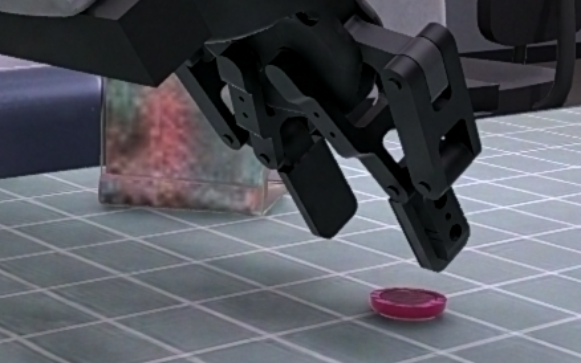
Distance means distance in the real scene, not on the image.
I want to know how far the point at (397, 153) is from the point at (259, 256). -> 26.2 cm
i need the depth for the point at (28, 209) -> 72.4 cm
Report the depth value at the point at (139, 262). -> 63.7 cm
